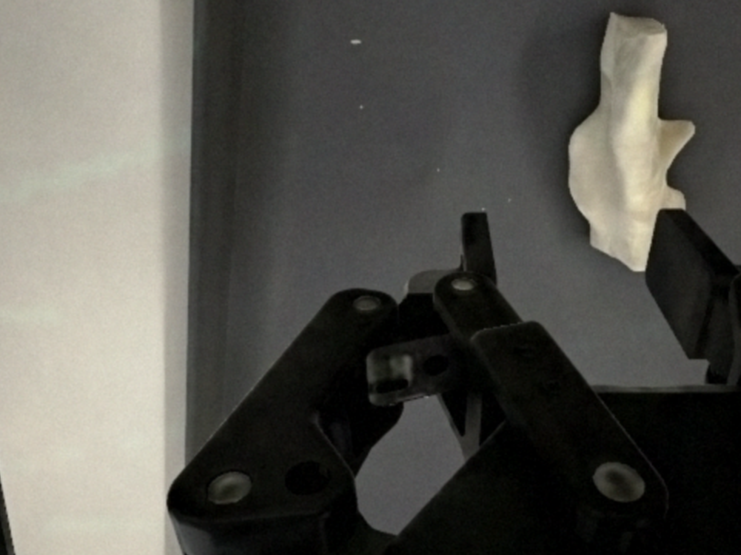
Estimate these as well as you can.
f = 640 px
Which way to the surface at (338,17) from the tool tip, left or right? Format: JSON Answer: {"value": "left"}
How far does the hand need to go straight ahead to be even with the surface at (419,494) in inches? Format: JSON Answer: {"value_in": 3}
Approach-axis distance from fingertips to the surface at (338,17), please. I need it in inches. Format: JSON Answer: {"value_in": 3}
